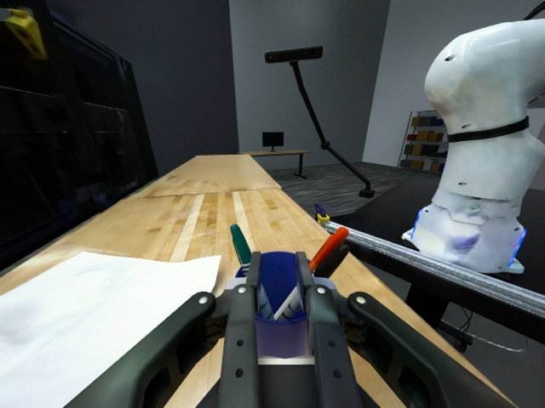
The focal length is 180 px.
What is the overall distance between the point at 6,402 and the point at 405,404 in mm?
303

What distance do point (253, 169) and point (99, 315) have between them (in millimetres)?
1043

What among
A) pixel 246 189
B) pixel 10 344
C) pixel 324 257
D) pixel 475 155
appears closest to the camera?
pixel 324 257

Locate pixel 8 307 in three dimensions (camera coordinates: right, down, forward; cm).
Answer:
(-34.8, 13.6, 23.6)

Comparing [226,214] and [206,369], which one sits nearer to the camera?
[206,369]

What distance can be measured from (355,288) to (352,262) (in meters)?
0.06

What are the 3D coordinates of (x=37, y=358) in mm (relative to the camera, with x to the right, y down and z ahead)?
(-238, 157, 182)

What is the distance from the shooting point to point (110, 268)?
30.5 cm

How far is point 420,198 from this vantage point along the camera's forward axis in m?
0.77

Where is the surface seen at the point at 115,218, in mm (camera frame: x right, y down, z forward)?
(-430, 41, 490)

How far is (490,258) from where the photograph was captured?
0.32 meters

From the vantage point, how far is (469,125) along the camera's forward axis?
0.955 feet

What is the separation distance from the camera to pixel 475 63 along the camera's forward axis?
0.803 feet

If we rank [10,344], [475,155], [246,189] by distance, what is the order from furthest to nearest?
[246,189] → [475,155] → [10,344]

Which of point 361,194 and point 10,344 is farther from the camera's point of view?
point 361,194

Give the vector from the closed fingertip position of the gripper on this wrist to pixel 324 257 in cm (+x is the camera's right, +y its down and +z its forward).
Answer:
(4.0, 0.1, 1.5)

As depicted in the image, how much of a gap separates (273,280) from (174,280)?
16.6 cm

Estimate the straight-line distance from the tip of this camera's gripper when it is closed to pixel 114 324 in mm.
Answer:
229

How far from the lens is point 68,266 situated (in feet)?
1.01

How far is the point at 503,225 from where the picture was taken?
0.31 metres

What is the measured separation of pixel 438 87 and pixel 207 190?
27.98 inches

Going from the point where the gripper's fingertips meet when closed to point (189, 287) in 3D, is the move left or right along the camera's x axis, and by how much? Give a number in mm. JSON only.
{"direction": "left", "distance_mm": 123}

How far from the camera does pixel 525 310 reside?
274mm

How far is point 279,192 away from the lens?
28.08 inches

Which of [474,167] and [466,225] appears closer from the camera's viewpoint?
[474,167]

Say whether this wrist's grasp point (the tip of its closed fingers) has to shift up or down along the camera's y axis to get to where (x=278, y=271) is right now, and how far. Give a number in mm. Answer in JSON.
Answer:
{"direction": "down", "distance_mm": 30}

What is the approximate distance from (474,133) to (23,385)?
0.63 meters
